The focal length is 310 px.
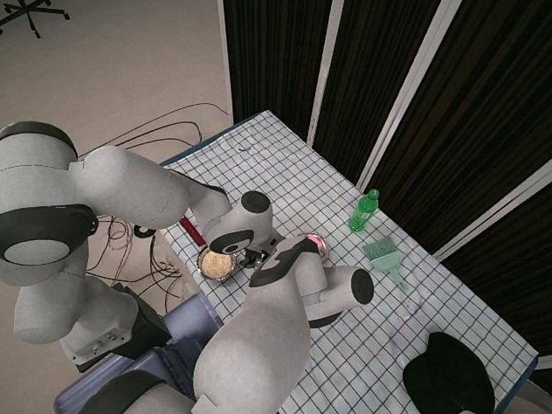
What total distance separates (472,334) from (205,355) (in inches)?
39.92

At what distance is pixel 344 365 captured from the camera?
0.94m

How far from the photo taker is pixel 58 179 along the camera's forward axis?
1.385 ft

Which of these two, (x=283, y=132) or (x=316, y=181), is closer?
(x=316, y=181)

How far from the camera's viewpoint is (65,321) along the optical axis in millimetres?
625

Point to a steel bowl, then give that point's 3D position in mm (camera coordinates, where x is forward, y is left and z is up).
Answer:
(207, 249), at (1075, 235, -145)

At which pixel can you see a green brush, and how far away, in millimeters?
[389,264], 1102 millimeters

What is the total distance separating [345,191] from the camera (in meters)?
1.27

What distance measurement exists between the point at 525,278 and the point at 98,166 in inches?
53.89

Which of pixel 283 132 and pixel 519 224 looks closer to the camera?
pixel 519 224

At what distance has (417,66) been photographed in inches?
40.95

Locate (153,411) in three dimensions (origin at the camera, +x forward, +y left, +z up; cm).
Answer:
(28.0, 11.0, -18.3)

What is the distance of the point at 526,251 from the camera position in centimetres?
108.5

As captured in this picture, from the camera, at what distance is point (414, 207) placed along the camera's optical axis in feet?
4.64

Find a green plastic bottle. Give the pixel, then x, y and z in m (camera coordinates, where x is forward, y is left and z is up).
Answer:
[357,224], at (1.118, -0.291, -0.064)

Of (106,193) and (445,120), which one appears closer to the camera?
(106,193)

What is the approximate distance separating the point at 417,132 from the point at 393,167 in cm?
22.0

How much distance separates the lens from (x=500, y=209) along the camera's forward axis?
3.619 feet

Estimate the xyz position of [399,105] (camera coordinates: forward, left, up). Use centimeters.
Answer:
(117.5, -46.2, 38.0)

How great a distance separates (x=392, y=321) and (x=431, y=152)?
645 millimetres

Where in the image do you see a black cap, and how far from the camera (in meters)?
[438, 384], 0.895 meters
